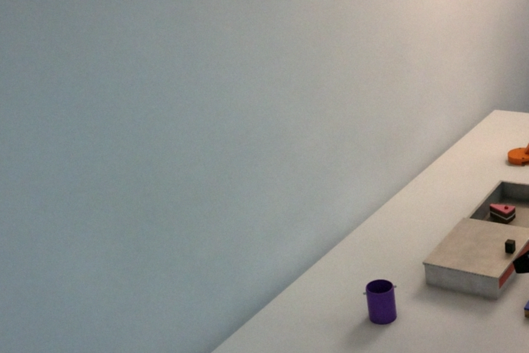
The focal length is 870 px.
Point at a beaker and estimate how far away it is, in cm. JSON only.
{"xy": [379, 289], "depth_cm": 158.8}
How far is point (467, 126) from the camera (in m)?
2.186
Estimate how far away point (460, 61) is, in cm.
209.7
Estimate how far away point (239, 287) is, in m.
1.627
